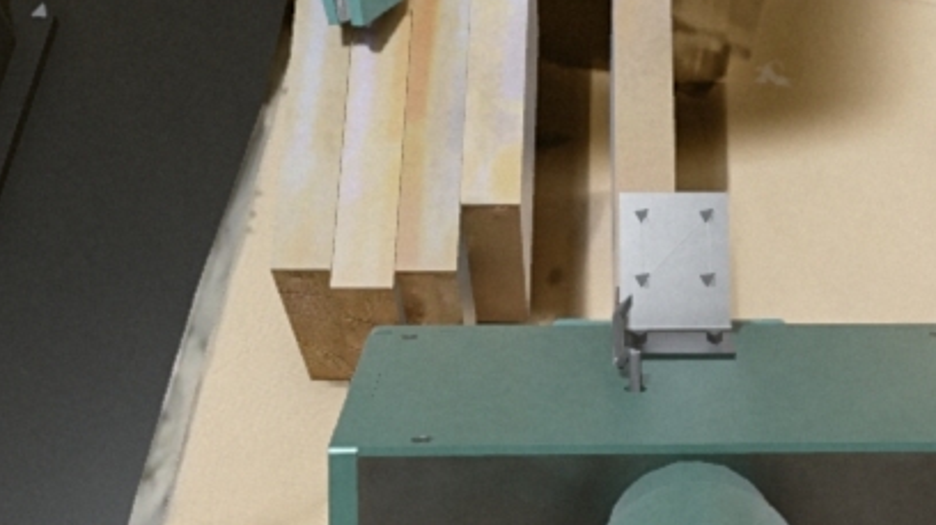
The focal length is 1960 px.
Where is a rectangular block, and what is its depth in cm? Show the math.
Position in the image: (636, 40)
Endpoints: (610, 134), (673, 134)
Span in pixels = 673 - 610 = 63 px
True span: about 2.1 cm
Distance from the camera = focal length * true span / span in pixels = 1960 * 2.1 / 63 = 65.3 cm
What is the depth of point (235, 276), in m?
0.717
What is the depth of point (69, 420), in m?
1.097
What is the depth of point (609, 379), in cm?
44.6
